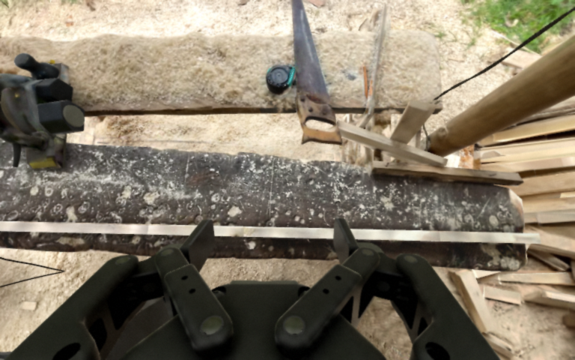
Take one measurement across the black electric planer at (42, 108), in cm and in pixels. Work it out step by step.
Actual size ≈ 29.5 cm
Opposite edges: (42, 62), (42, 170)
Size in the image = 170 - 62 = 108 px
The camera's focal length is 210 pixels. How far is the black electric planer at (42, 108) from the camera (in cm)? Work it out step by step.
Depth = focal length × actual size / size in the image = 210 × 29.5 / 108 = 57.4 cm
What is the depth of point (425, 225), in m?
0.55
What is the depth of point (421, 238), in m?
0.52
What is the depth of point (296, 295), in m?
0.09
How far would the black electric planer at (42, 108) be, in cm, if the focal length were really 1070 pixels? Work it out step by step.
Depth = focal length × actual size / size in the image = 1070 × 29.5 / 108 = 292.3 cm
